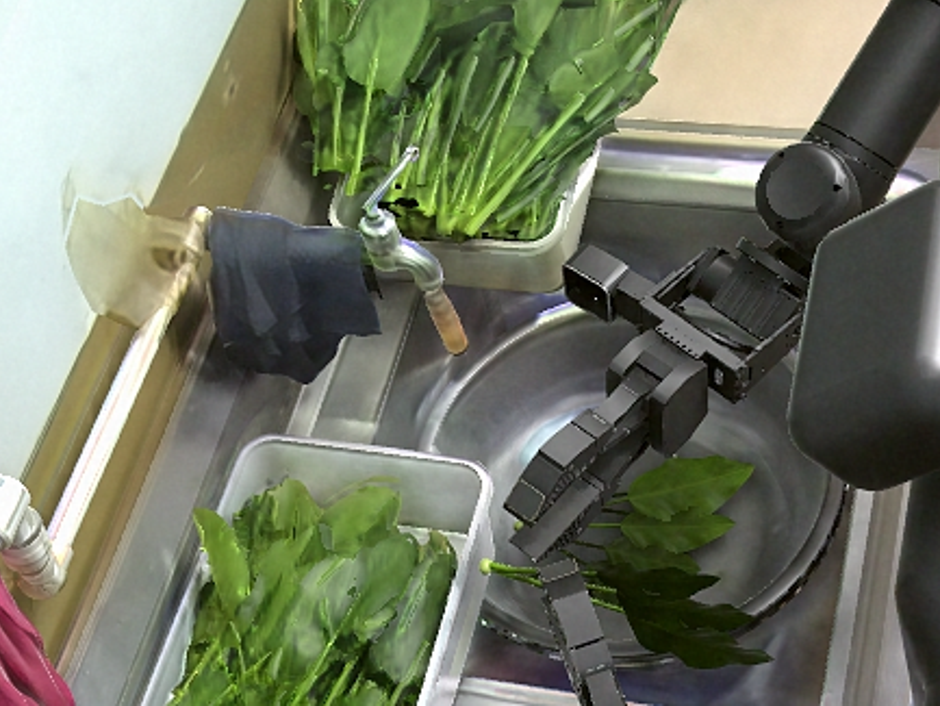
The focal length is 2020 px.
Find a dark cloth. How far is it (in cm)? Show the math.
Position in the image: (283, 292)
Edge pixels: (206, 286), (377, 312)
Size in pixels = √((377 − 206)² + (312 − 286)²) = 173 px
Actual size ≈ 13.4 cm
Depth = focal length × actual size ÷ size in pixels = 2020 × 13.4 ÷ 173 = 156.5 cm
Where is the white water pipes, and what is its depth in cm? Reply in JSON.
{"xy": [46, 550], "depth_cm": 132.2}
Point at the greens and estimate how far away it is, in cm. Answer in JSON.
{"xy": [528, 77], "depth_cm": 169.4}
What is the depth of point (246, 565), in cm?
148.7
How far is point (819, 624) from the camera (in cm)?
180.5
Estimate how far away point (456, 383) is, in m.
1.86
